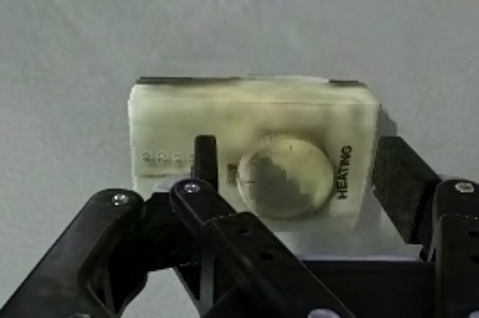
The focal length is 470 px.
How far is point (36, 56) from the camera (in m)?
0.237
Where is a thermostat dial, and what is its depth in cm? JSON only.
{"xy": [274, 164], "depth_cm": 20.9}
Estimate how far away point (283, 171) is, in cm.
21.0
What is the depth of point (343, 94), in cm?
21.4
